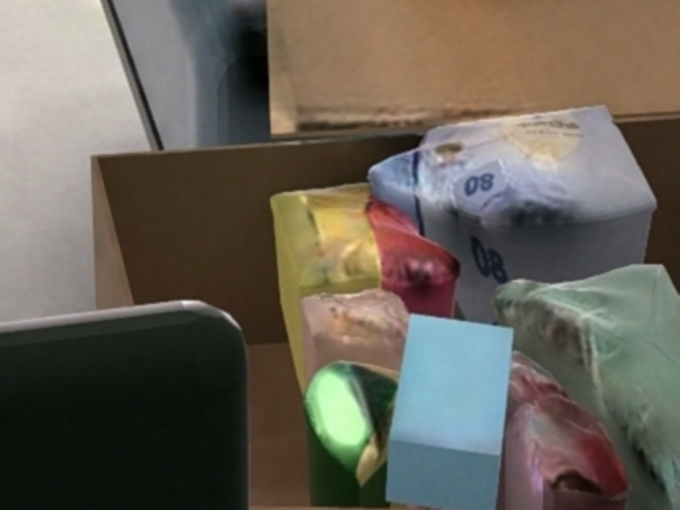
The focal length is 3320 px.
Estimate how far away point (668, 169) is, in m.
2.341
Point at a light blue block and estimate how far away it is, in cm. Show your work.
Pixel: (461, 375)
Edge pixels: (395, 408), (505, 420)
Size in the image = sqrt((505 - 395)^2 + (420 - 408)^2) = 111 px
True size ≈ 6.8 cm
Distance from the camera = focal length * true size / size in the image = 3320 * 6.8 / 111 = 203.4 cm
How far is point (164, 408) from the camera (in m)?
1.309
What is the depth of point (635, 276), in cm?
218.4
